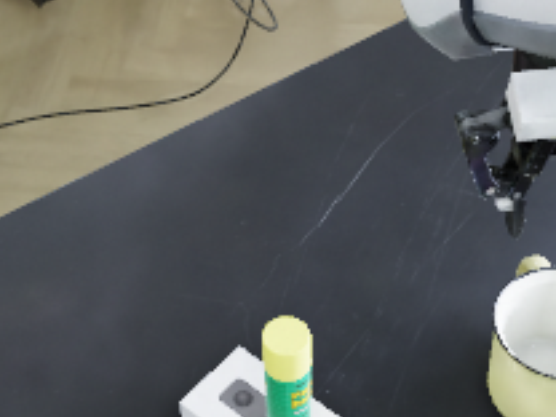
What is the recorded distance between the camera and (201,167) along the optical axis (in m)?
1.086

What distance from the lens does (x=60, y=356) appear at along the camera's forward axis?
954mm

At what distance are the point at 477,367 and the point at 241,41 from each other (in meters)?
1.366

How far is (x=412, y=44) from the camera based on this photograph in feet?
3.883

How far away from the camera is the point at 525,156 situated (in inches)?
33.19

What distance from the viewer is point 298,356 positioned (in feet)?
2.501

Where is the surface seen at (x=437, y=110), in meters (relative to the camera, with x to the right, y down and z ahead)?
(0.140, -0.087, 1.123)

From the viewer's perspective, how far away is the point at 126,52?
7.488 feet

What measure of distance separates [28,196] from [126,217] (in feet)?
3.428

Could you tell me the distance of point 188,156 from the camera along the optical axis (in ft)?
3.594

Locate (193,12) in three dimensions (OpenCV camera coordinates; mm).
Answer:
(-161, -374, 2351)

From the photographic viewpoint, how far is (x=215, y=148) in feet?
3.612
